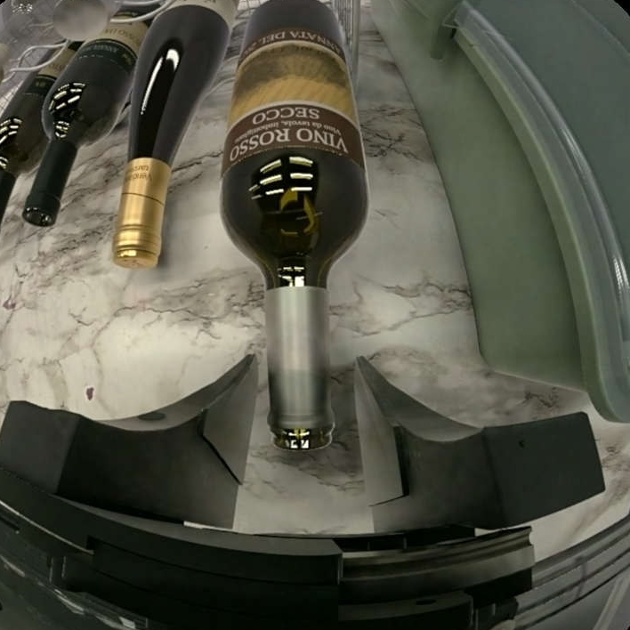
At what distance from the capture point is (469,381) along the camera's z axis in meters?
0.16

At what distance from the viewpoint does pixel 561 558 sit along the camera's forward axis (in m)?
0.14

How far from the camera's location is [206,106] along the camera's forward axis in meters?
0.21

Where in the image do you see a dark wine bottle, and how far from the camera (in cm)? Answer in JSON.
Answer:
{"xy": [285, 73], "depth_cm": 11.6}

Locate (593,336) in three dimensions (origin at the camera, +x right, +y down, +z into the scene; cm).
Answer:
(7.7, 0.5, 5.9)

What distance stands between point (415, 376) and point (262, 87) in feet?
0.57

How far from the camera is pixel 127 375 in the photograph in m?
0.17

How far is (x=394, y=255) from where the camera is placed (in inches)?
6.98

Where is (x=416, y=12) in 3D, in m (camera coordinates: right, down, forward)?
(0.052, -0.151, 0.093)

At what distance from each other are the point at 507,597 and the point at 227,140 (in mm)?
175

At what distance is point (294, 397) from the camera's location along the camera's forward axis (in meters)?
0.12

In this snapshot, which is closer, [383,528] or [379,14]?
[383,528]

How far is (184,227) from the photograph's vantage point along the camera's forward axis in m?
0.19

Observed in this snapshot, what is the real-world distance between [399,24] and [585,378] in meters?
0.27

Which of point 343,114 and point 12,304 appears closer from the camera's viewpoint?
point 343,114

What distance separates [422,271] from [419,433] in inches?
5.15

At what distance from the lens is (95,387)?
0.551 feet
